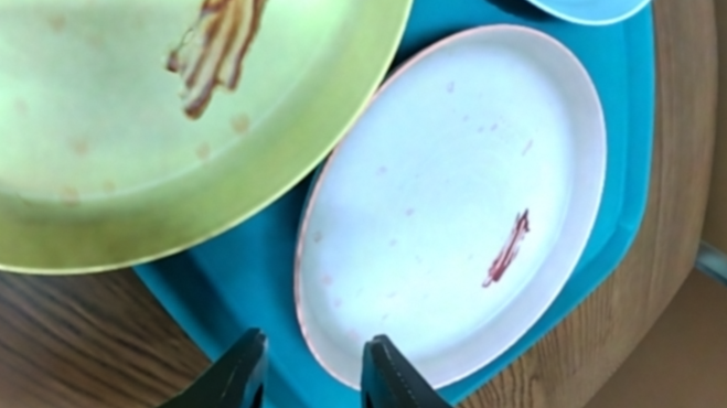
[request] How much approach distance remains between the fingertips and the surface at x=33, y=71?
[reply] 20 mm
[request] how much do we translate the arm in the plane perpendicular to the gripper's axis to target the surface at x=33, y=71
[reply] Left: 74 mm, up: 71 mm
